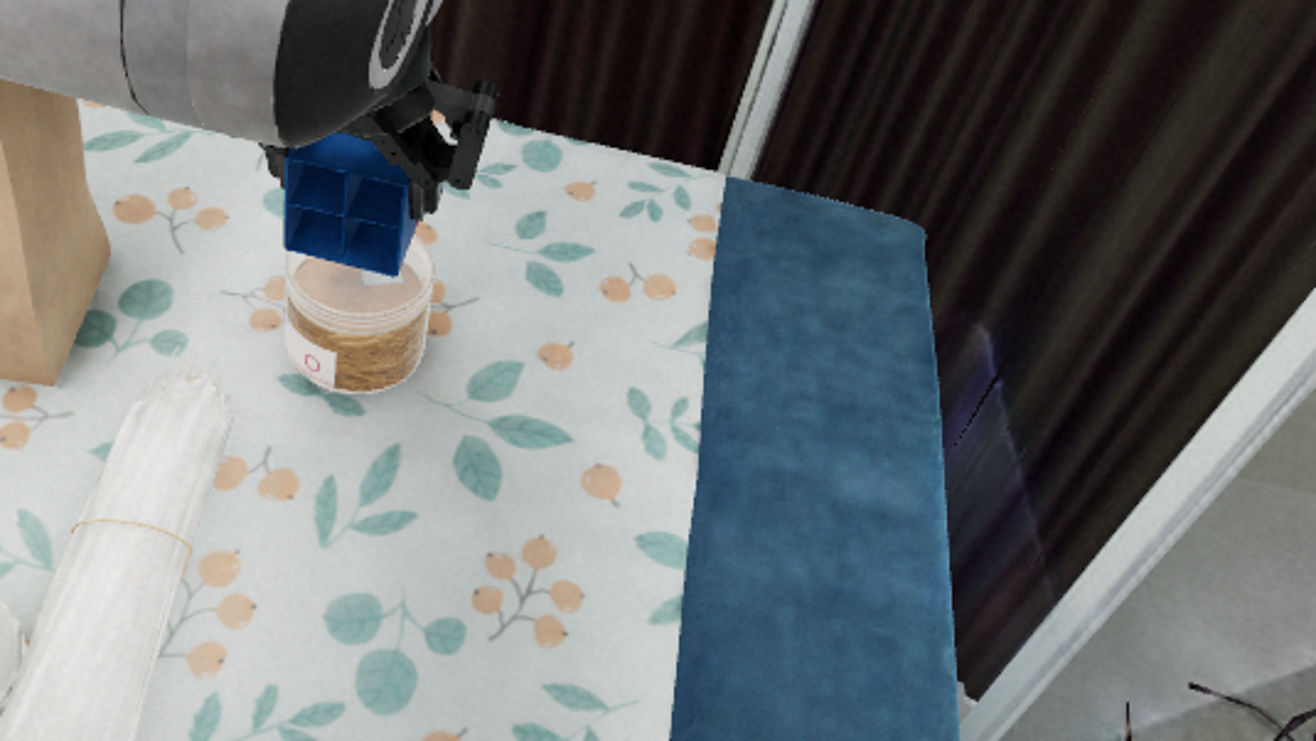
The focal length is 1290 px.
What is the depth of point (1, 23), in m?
0.369
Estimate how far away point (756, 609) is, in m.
0.686
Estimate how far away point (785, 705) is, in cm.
64.9
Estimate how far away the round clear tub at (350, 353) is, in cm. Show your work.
Actual size ~ 7.8 cm
Opposite edges: (285, 339), (422, 351)
Size in the image = sqrt((422 - 285)**2 + (351 - 339)**2) = 138 px
Distance from the camera = focal length * actual size / size in the image = 1290 * 7.8 / 138 = 72.9 cm
